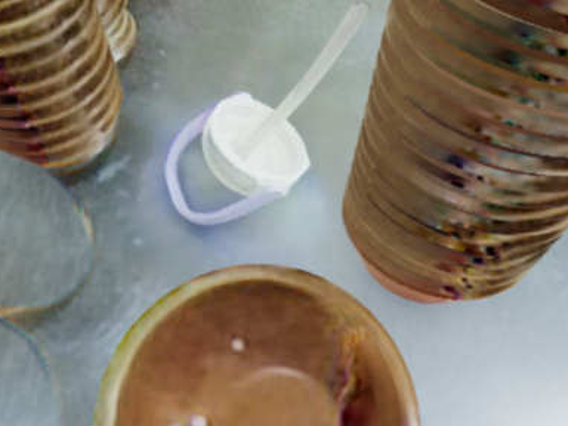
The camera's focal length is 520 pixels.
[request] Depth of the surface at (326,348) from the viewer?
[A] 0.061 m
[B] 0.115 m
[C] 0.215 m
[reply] [C]
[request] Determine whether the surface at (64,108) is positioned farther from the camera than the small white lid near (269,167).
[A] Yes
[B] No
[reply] [B]
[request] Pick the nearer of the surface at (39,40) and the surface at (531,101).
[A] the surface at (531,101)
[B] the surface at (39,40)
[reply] [A]
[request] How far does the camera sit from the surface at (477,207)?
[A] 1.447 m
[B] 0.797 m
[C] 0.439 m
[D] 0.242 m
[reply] [D]
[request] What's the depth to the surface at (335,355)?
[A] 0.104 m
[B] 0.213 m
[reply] [B]
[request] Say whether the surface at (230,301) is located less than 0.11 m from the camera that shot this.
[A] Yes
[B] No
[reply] [B]
